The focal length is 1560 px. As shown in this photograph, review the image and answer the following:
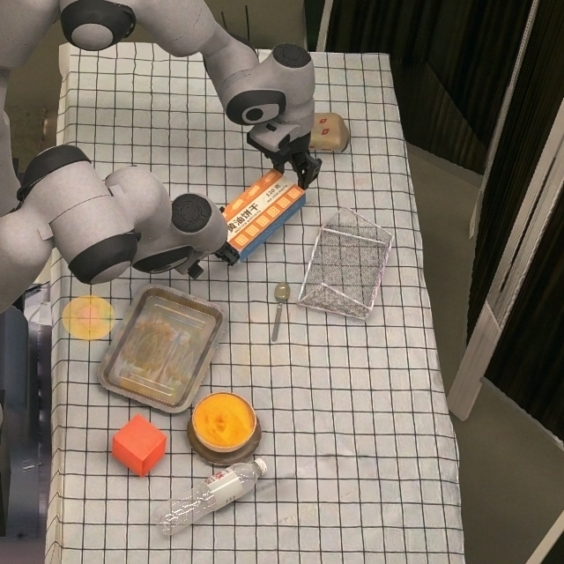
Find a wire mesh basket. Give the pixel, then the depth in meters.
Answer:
[341,313], 3.006 meters

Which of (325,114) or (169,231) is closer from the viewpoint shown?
(169,231)

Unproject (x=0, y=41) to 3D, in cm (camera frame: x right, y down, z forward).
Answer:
(-47.3, -40.3, 261.6)

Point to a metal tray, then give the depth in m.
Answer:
(152, 326), 2.947 m

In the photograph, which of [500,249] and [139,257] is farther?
[500,249]

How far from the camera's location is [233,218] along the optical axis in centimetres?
299.8

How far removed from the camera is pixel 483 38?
3.48 m

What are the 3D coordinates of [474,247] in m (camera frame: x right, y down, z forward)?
(0.467, -0.084, 3.776)

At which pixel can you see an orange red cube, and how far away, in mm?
(143,445), 2732 mm

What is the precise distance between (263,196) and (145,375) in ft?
1.40

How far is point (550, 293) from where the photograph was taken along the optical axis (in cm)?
320.0

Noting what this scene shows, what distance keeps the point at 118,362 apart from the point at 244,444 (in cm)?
28.4

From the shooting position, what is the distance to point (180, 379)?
2890mm

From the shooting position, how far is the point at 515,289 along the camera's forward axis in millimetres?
3266

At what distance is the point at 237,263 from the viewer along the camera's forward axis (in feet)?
9.83

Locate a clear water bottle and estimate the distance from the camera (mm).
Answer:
[211,500], 2710 mm

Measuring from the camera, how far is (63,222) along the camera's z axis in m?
2.29

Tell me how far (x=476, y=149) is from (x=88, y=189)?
171.9cm

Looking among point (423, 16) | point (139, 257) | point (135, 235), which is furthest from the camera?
point (423, 16)

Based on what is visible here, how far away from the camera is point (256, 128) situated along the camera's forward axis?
2907 mm

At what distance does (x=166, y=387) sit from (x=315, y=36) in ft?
5.63
